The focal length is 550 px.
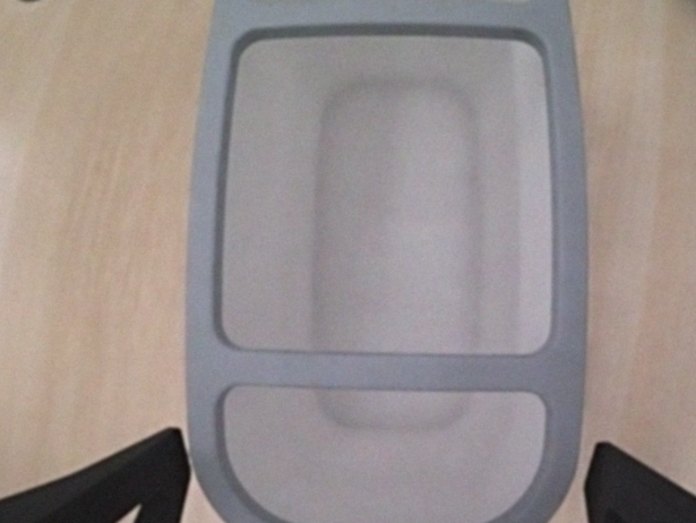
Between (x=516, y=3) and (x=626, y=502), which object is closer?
(x=626, y=502)

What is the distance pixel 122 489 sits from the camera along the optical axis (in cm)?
8.6

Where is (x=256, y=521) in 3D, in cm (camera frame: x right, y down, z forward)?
(-1.9, 5.1, 9.9)

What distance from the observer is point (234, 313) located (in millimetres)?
133

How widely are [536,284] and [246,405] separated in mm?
81

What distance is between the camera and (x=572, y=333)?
3.82 inches

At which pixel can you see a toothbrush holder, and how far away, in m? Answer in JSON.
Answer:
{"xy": [371, 281], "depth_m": 0.213}

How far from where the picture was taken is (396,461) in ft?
0.543

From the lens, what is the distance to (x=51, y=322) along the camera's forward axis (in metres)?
0.228

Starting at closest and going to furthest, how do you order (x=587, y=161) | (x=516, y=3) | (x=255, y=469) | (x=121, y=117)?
(x=516, y=3), (x=255, y=469), (x=587, y=161), (x=121, y=117)

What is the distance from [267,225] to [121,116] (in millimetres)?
123

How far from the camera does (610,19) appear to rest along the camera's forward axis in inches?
8.52

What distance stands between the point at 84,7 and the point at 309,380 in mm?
249

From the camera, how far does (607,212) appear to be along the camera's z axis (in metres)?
0.208

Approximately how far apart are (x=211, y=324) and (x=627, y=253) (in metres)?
0.174

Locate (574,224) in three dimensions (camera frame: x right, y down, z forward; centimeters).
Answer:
(4.3, -0.8, 9.9)

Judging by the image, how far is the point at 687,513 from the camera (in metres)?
0.065

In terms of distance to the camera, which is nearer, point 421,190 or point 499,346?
point 499,346
